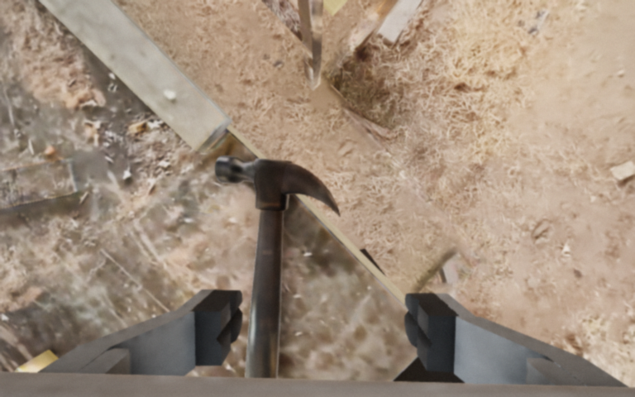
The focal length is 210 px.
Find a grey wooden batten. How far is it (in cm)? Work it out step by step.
Location: (101, 17)
Edge pixels: (119, 78), (155, 41)
Apparent size = √((155 - 119)² + (78 - 41)²) = 52 px
Physical size ≈ 5.2 cm
Depth = focal length · physical size / apparent size = 210 · 5.2 / 52 = 21.0 cm
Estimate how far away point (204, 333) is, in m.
0.065
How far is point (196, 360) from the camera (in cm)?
6.5
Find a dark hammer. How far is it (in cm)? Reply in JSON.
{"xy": [260, 341], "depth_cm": 20.9}
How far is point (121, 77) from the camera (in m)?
0.208
